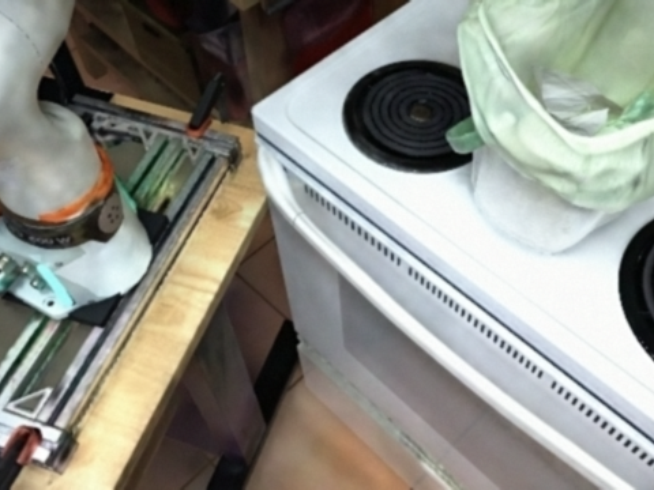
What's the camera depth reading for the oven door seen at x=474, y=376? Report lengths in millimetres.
707
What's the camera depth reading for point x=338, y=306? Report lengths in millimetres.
1065
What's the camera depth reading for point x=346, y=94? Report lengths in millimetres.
867
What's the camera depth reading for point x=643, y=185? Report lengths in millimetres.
569
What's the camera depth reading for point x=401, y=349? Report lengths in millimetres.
974
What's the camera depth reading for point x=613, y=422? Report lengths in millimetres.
657
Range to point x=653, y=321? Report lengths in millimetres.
671
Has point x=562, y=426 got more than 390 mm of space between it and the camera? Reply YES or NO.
YES
